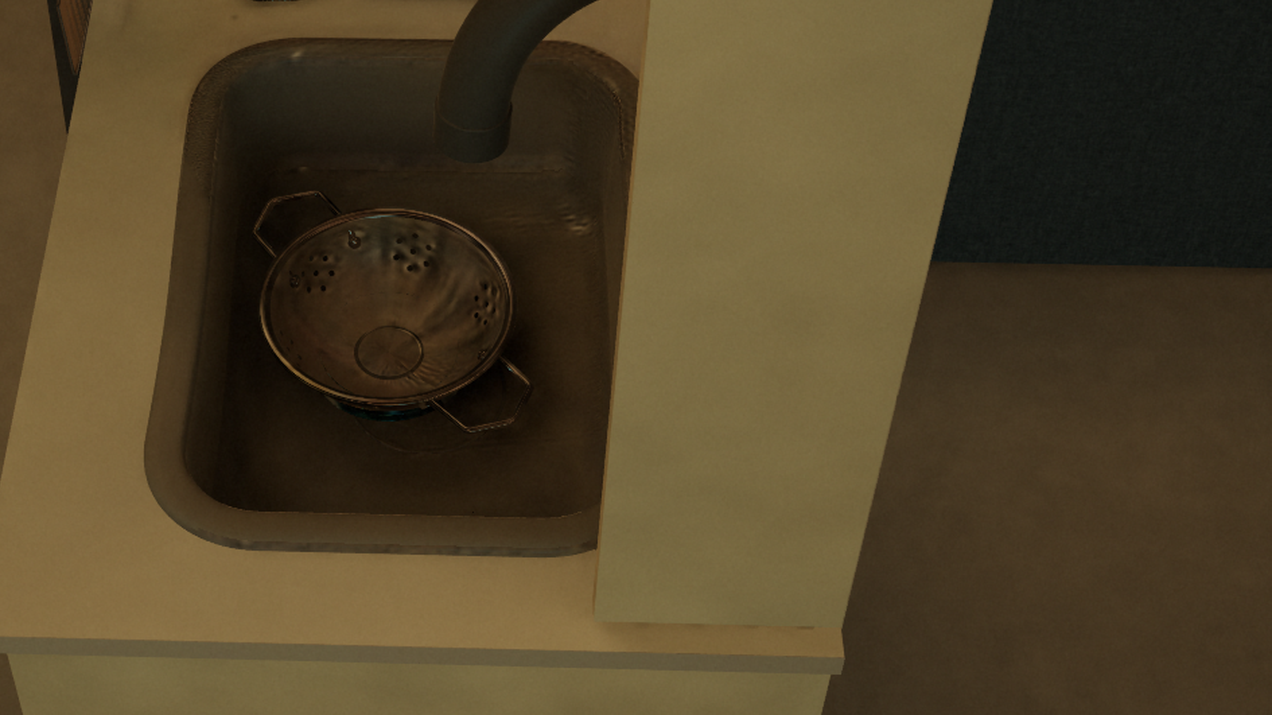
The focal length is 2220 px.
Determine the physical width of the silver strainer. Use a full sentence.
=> To grasp the silver strainer, the gripper must open about 9.9 cm.
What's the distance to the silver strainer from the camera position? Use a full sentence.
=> Relative to the camera, the silver strainer sits at a depth of 88.0 cm.
